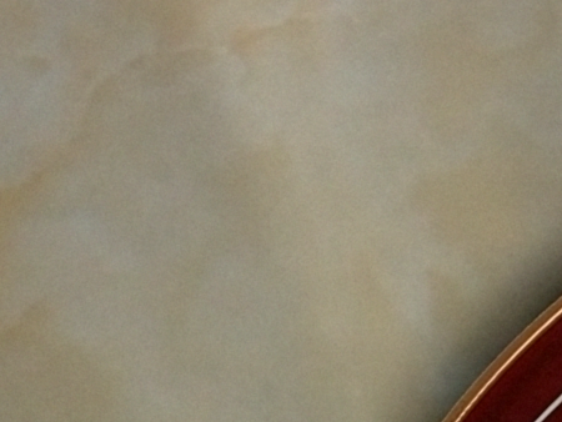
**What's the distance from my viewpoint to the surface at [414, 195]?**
Roughly 238 millimeters.

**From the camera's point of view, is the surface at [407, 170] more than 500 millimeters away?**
Nope.

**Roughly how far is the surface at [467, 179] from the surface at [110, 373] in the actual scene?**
Roughly 89 millimeters.

